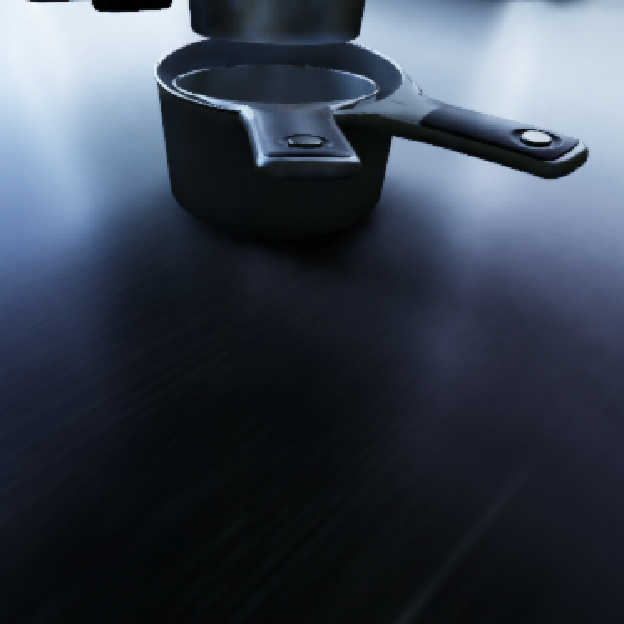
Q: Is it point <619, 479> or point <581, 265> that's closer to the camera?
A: point <619, 479>
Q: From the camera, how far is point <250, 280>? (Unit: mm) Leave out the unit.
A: 250
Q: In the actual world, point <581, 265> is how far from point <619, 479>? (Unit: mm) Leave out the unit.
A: 94
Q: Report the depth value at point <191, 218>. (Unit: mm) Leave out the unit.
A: 280
